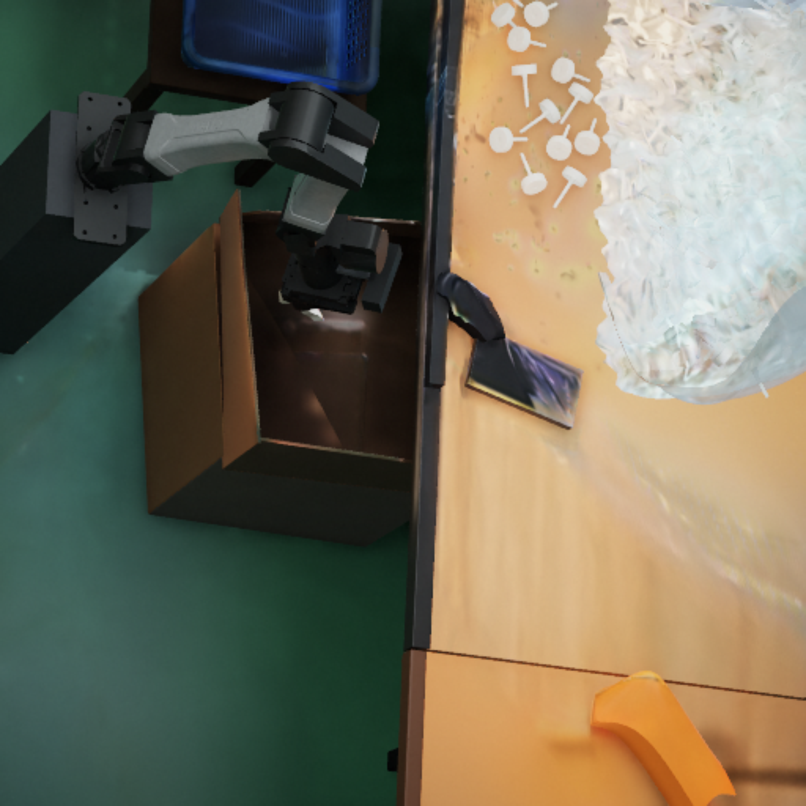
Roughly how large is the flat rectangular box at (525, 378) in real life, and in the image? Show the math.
Physical span: about 16.0 cm
Opposite edges: (470, 356), (577, 400)
Span in the image = sqrt((577 - 470)^2 + (400 - 356)^2) = 116 px
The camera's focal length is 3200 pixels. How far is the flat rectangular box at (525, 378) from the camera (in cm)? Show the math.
Depth = focal length * physical span / span in the image = 3200 * 16.0 / 116 = 441.4 cm
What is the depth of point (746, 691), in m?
4.275
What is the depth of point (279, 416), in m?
4.363
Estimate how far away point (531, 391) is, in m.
4.227
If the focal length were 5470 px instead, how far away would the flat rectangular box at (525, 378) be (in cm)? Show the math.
Depth = focal length * physical span / span in the image = 5470 * 16.0 / 116 = 754.5 cm
